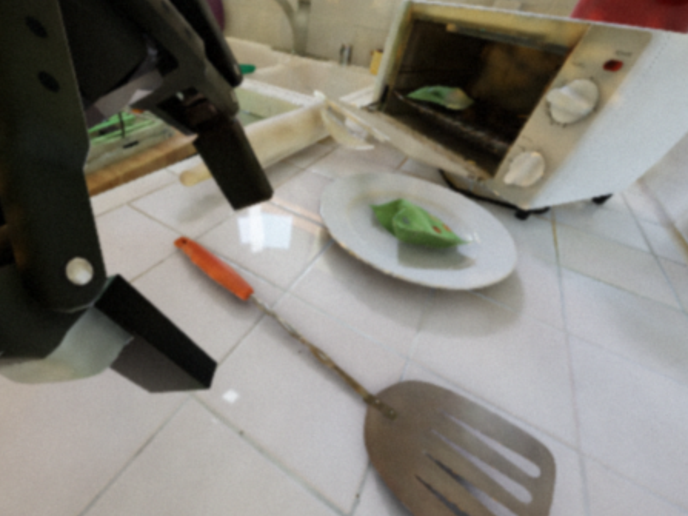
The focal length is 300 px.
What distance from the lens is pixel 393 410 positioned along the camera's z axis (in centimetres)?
19.4

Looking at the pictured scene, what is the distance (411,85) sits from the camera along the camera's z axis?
0.613 metres

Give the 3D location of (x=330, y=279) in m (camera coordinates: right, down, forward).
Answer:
(-0.021, 0.021, 0.282)

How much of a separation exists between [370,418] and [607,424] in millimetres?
169

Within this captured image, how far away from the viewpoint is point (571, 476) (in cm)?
20.8

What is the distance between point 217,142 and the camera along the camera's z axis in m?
0.118

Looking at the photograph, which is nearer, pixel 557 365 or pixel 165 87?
pixel 165 87

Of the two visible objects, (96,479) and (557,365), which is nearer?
(96,479)

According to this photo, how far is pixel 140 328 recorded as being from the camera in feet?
0.173

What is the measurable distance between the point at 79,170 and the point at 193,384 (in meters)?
0.053

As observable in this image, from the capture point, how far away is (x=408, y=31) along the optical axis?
21.08 inches

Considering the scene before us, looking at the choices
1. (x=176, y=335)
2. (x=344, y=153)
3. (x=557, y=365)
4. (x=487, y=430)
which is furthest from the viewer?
(x=344, y=153)

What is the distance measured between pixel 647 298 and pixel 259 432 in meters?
0.417

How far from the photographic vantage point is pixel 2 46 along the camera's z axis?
0.034 metres

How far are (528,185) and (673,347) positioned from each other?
20.3 cm

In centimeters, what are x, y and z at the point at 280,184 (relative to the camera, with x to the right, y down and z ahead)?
(-9.7, -10.0, 39.8)

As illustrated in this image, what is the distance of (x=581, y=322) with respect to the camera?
323 millimetres
